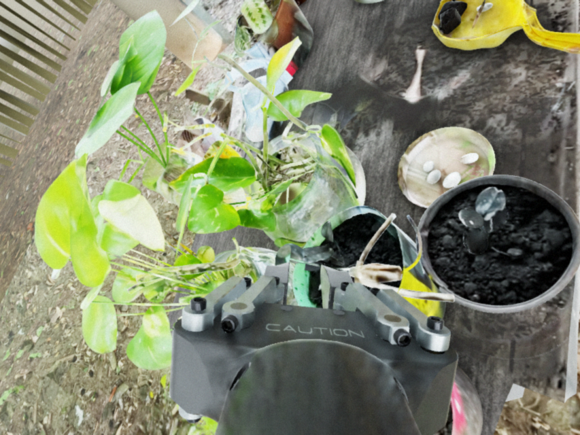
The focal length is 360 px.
Depth difference? the spot at pixel (x=125, y=83) vs. the round pot at (x=471, y=253). I need it in inches. Answer in JSON.

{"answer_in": 6.9}

Depth difference? the spot at pixel (x=104, y=87) vs. the spot at pixel (x=312, y=395). I need it in inches. Answer in JSON.

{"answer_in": 20.7}

Depth difference? the spot at pixel (x=83, y=166) vs. the spot at pixel (x=354, y=357). I need it in inches. Answer in JSON.

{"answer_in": 5.9}

Depth difference? the spot at pixel (x=134, y=272) vs. the spot at pixel (x=379, y=428). I need it in inches. Answer in JSON.

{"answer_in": 13.2}

Please estimate how far the round pot at (x=471, y=253) lies from the spot at pixel (x=83, y=166). I need it in inches. Answer in JSON.

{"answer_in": 12.3}

